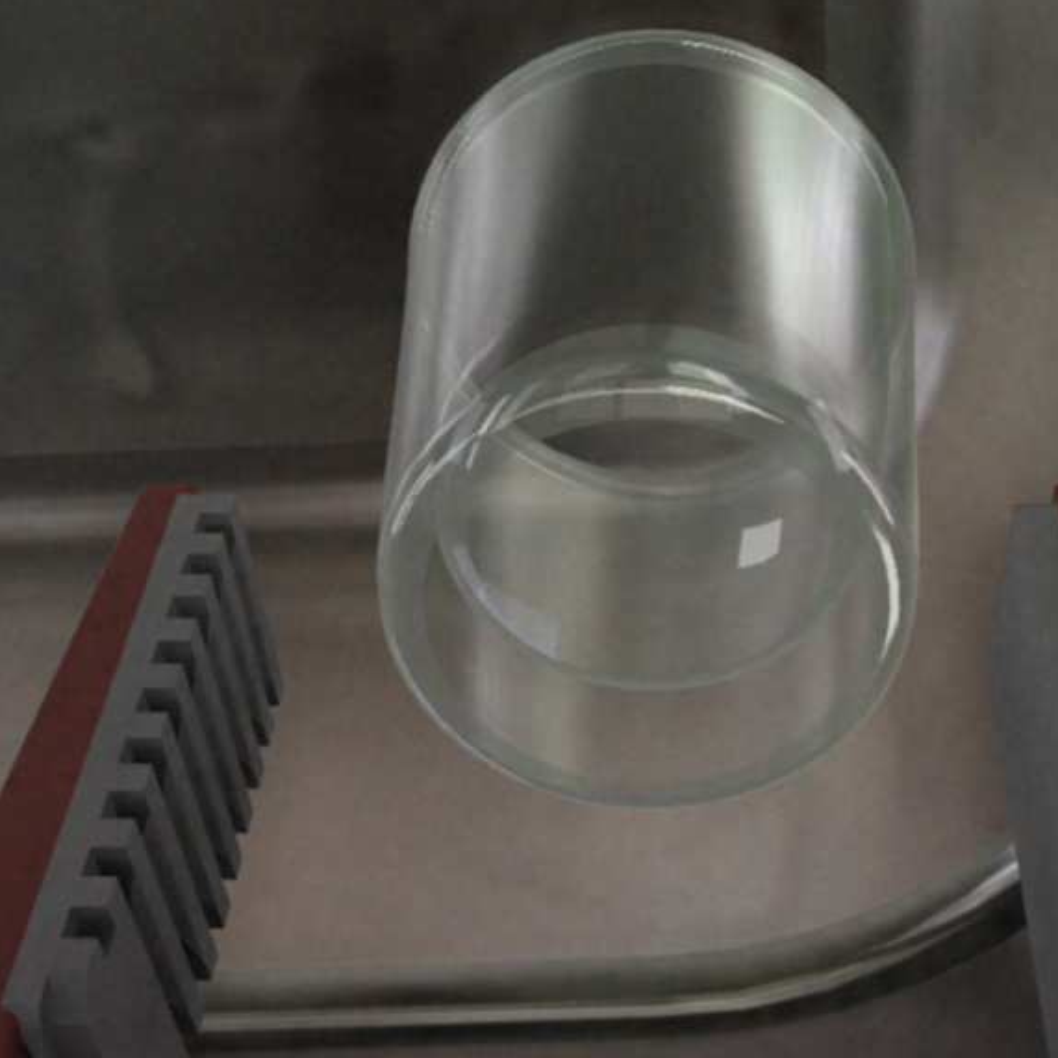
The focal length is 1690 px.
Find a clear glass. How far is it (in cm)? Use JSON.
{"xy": [629, 321], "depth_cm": 11.9}
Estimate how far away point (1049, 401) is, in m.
0.151
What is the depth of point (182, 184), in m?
0.170
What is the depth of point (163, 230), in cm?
17.3
